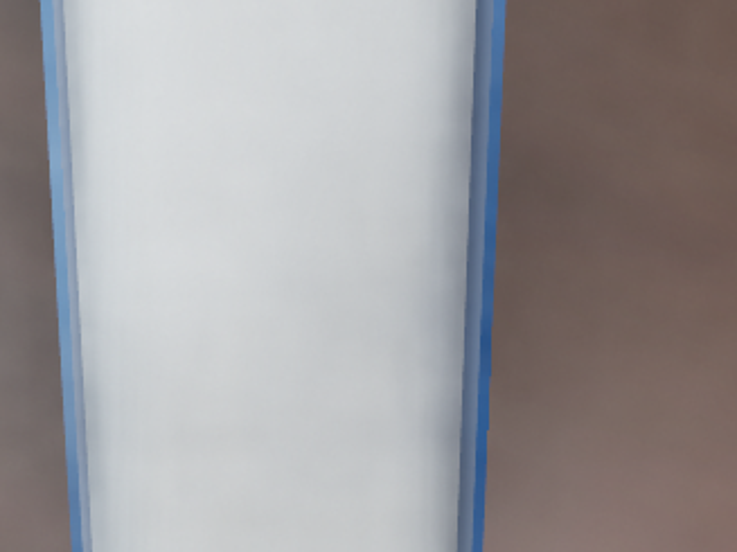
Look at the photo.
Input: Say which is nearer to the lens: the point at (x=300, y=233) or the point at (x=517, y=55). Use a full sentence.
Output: Of the point at (x=300, y=233) and the point at (x=517, y=55), the camera is closer to the point at (x=300, y=233).
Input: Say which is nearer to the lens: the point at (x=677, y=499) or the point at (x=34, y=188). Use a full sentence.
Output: Of the point at (x=677, y=499) and the point at (x=34, y=188), the camera is closer to the point at (x=34, y=188).
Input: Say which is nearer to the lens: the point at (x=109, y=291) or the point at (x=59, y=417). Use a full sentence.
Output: Of the point at (x=109, y=291) and the point at (x=59, y=417), the camera is closer to the point at (x=109, y=291).
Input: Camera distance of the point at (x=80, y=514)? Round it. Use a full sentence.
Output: The range from the camera to the point at (x=80, y=514) is 4 in.
